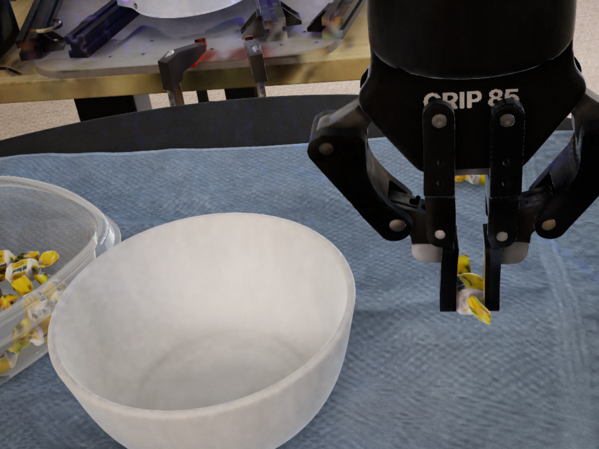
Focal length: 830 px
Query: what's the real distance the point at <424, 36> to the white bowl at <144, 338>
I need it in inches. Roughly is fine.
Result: Roughly 11 inches.
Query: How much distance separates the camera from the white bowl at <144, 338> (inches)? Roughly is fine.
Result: Roughly 19 inches.
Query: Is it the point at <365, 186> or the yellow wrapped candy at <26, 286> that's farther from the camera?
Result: The yellow wrapped candy at <26, 286>.
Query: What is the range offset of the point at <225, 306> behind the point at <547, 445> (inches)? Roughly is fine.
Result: Roughly 3 inches.
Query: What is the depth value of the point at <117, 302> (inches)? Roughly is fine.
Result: Roughly 19 inches.
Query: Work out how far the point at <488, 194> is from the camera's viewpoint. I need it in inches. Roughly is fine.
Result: Roughly 13 inches.
